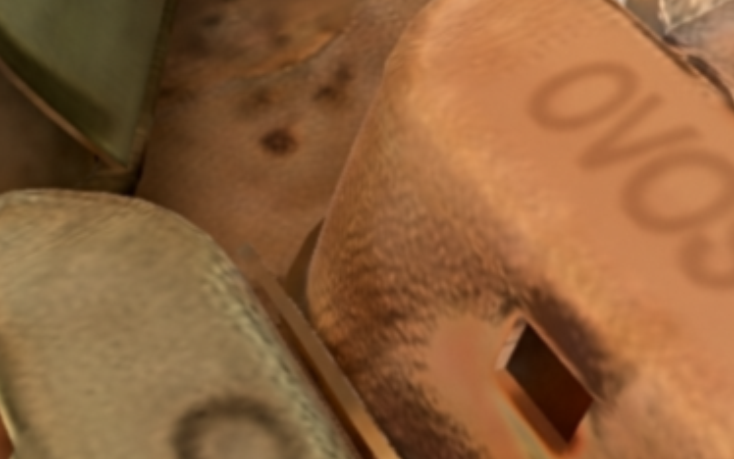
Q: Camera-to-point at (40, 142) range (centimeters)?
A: approx. 18.4 cm
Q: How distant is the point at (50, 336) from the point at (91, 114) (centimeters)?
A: approx. 6.6 cm
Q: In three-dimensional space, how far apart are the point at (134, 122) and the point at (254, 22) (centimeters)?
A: approx. 6.8 cm
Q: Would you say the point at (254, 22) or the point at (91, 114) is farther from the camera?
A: the point at (254, 22)
